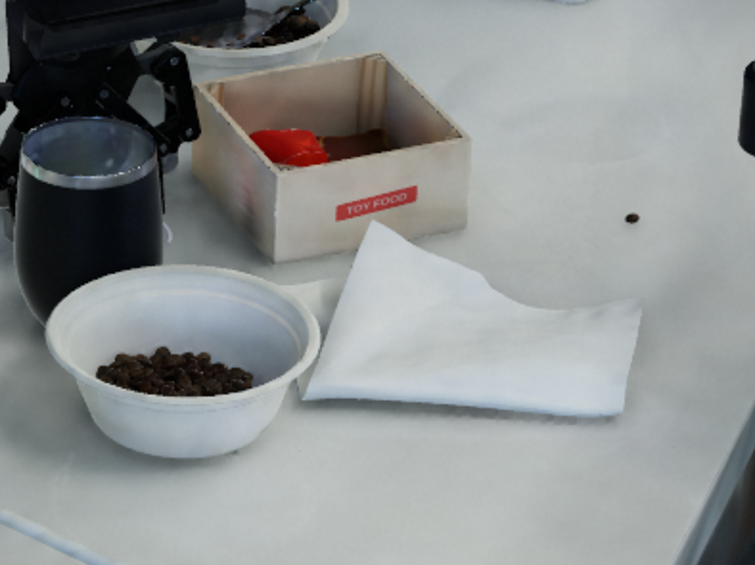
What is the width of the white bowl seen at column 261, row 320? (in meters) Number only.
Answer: 0.14
